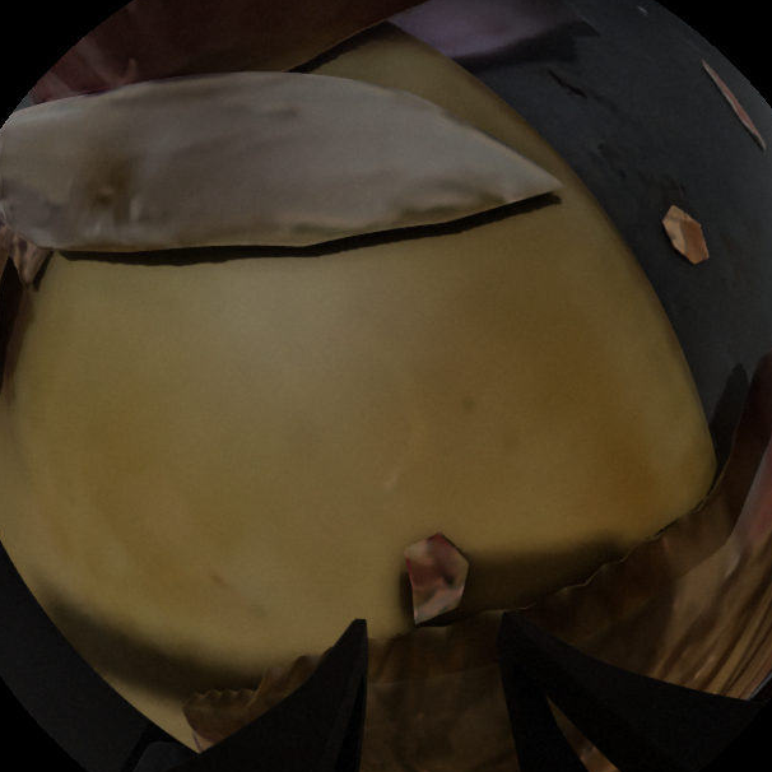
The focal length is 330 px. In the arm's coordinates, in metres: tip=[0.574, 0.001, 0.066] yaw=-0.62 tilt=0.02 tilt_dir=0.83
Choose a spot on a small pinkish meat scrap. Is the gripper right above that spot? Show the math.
Small pinkish meat scrap: pixel (675, 218)
Spot straight below the gripper: (426, 576)
Gap right in the image ≈ 0.134 m
Gap up in the image ≈ 0.150 m
Image right, in the arm's axes = (cos(yaw), sin(yaw)) = (cos(-0.62), sin(-0.62)) = (0.814, -0.581)
Image up, in the arm's axes = (-sin(yaw), cos(yaw)) = (0.581, 0.814)
Move = gap right × image right + gap up × image up = 0.134 × (0.814, -0.581) + 0.150 × (0.581, 0.814) = (0.196, 0.044) m
Goal = tip + move = (0.574, 0.001) + (0.196, 0.044) = (0.770, 0.045) m
Distance to move = √(0.196² + 0.044²) = 0.201 m
Lined up (within 0.02 m)? 0.201 ≥ 0.02, so no
